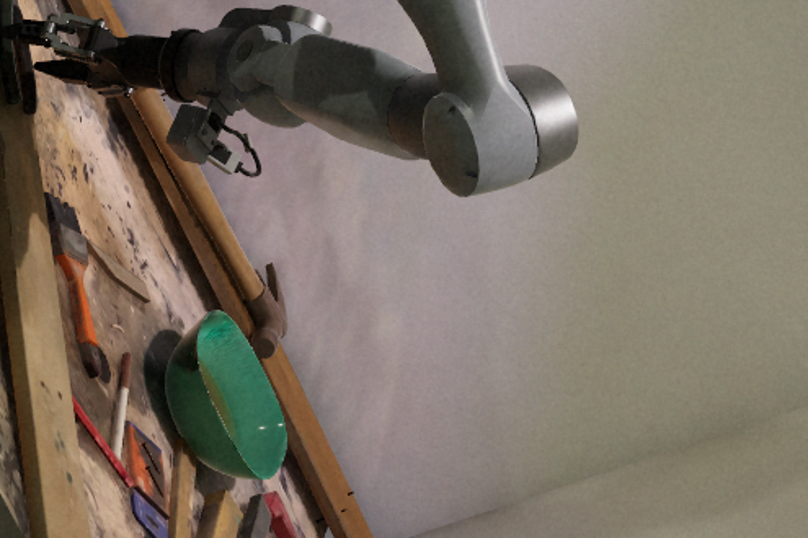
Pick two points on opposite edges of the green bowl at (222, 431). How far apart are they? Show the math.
Real size ≈ 16.7 cm
Opposite edges: (186, 332), (260, 479)
Size in the image = √((260 − 186)² + (479 − 332)²) = 165 px
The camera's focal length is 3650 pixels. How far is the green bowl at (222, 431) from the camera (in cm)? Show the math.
Distance = focal length × real size ÷ size in the image = 3650 × 16.7 ÷ 165 = 369.4 cm
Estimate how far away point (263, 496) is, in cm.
373.0
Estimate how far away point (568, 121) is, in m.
2.985
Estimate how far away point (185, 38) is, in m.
3.349
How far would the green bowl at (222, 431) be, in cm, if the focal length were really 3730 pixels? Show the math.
Distance = focal length × real size ÷ size in the image = 3730 × 16.7 ÷ 165 = 377.5 cm
